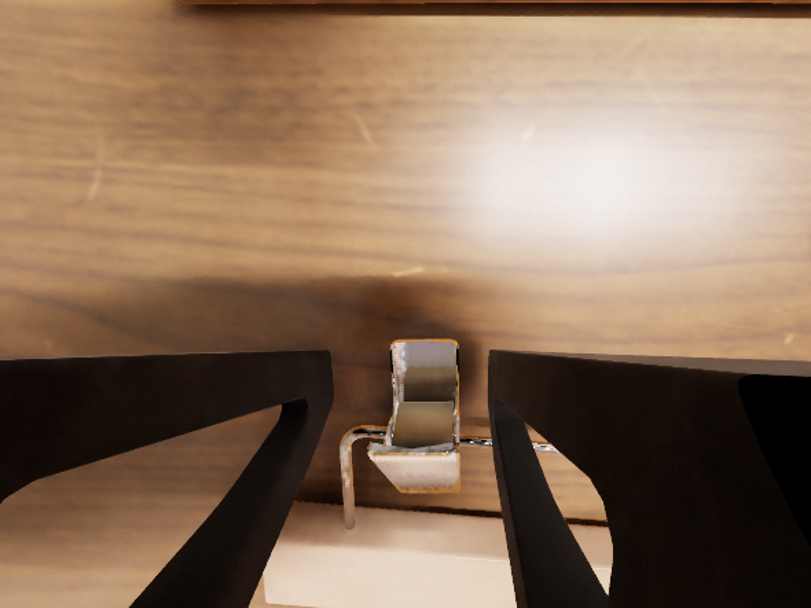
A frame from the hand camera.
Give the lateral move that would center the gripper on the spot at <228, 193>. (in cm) 4.7 centimeters to the left.
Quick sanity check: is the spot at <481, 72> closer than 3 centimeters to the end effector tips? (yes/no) No.
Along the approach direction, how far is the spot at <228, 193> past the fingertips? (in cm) Around 1.0 centimeters.
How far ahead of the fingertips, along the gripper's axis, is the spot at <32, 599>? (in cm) Around 1.2 centimeters.
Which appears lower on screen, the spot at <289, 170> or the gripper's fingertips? The gripper's fingertips.
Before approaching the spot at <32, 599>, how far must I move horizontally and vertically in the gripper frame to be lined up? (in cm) 14.2 centimeters to the left, 9.4 centimeters down.
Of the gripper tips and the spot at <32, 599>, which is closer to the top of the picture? The gripper tips.
